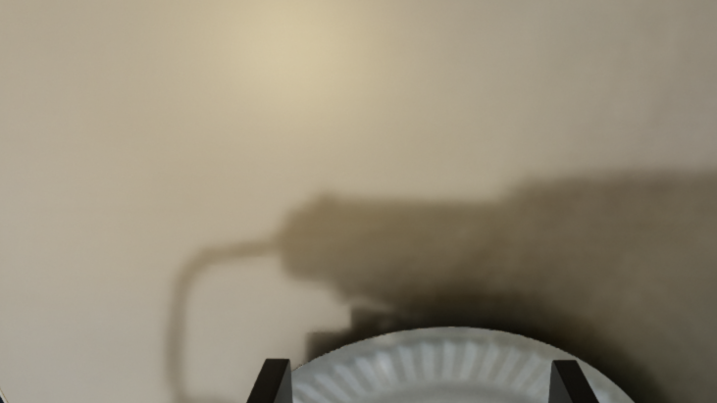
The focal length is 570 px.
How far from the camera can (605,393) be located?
23.9cm

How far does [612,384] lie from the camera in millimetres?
238

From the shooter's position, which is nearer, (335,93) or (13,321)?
(335,93)

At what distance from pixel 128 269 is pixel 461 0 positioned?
7.17 inches

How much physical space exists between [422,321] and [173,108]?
0.459 feet

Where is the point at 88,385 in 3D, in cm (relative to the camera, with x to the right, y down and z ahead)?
(-12.2, 8.4, 26.8)

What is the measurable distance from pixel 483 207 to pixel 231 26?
12.8cm

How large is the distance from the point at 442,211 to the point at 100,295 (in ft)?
0.508

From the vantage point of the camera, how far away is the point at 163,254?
0.839ft

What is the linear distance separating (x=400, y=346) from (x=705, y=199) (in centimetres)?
14.5

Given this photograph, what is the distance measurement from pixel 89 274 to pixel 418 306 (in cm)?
14.4

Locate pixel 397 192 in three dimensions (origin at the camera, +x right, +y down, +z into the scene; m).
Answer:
(0.017, -0.004, 0.244)

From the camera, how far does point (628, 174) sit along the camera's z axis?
0.236 meters

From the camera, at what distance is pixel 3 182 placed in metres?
0.255

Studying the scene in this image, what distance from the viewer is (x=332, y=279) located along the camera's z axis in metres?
0.252

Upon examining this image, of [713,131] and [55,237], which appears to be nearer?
[713,131]

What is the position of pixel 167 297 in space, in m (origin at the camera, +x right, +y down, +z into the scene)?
(-0.084, 0.042, 0.259)

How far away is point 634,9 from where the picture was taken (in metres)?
0.226

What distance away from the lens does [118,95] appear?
24.6 cm

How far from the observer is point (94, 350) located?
0.869ft

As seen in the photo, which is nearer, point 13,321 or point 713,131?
point 713,131
